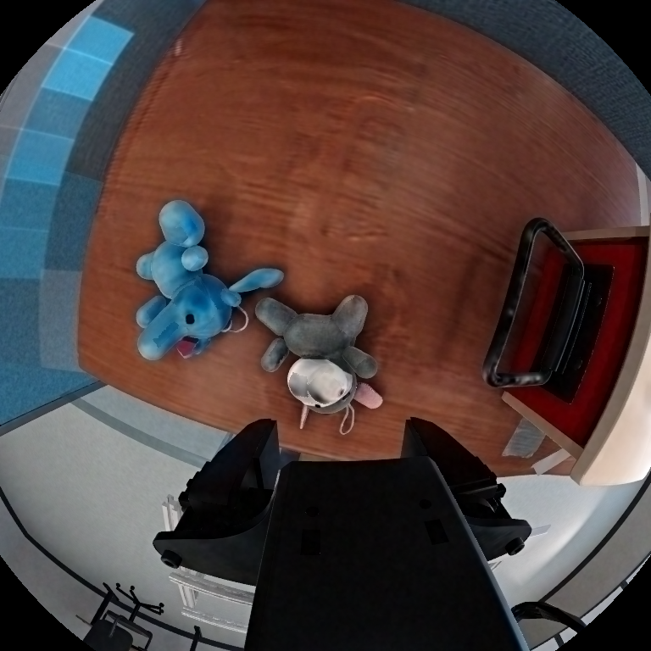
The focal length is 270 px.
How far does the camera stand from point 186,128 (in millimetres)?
139

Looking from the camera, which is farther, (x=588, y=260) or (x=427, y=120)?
(x=427, y=120)

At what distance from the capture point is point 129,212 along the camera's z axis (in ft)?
0.49

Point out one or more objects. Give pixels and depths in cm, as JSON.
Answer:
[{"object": "blue elephant plush toy", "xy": [191, 307], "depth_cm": 12.7}, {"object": "drawer", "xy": [557, 338], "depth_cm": 12.1}]

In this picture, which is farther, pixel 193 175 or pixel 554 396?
pixel 193 175

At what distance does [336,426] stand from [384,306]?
0.09m

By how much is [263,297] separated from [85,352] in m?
0.17

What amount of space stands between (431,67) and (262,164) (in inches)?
5.97

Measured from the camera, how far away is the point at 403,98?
136 millimetres

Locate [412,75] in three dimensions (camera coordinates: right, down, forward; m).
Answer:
(0.062, -0.179, 0.131)

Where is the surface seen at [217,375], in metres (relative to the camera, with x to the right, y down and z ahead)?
(-0.072, 0.033, 0.171)

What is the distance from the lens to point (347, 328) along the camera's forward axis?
143 mm

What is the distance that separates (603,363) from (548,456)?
0.554 feet

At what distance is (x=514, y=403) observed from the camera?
154 millimetres

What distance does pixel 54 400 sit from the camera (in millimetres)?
228

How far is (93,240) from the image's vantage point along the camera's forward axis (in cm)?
15.2

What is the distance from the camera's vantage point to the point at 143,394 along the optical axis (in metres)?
0.17
